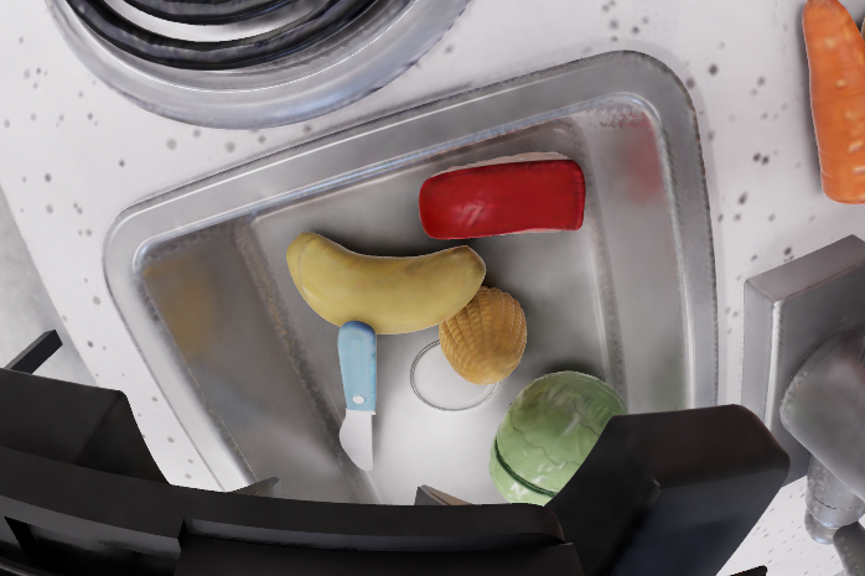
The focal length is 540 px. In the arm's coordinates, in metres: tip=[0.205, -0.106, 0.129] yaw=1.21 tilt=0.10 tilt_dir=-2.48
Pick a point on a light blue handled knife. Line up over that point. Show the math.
Light blue handled knife: pixel (360, 421)
Where the gripper would land: (367, 375)
Gap right in the image ~ -0.002 m
Gap up in the image ~ -0.034 m
Image right, in the arm's axes = (cos(yaw), sin(yaw)) = (cos(1.21), sin(1.21)) = (0.353, 0.936)
Image up, in the arm's axes = (-sin(yaw), cos(yaw)) = (-0.936, 0.353)
Move = gap right * image right + gap up * image up = -0.002 * (0.353, 0.936) + (-0.034) * (-0.936, 0.353) = (0.031, -0.014) m
Target = tip + move = (0.205, -0.106) + (0.031, -0.014) = (0.236, -0.120) m
Length of the move = sqrt(0.031**2 + (-0.014)**2) = 0.034 m
Lined up to begin with (within 0.02 m)? 0.034 >= 0.02, so no
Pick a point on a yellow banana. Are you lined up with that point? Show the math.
Yellow banana: pixel (381, 294)
Where the gripper would land: (367, 375)
Gap right in the image ~ 0.003 m
Gap up in the image ~ 0.037 m
Image right, in the arm's axes = (cos(yaw), sin(yaw)) = (cos(1.21), sin(1.21)) = (0.353, 0.936)
Image up, in the arm's axes = (-sin(yaw), cos(yaw)) = (-0.936, 0.353)
Move = gap right * image right + gap up * image up = 0.003 * (0.353, 0.936) + 0.037 * (-0.936, 0.353) = (-0.034, 0.016) m
Target = tip + move = (0.205, -0.106) + (-0.034, 0.016) = (0.171, -0.090) m
Length of the move = sqrt((-0.034)**2 + 0.016**2) = 0.038 m
Lined up (within 0.02 m)? 0.038 >= 0.02, so no
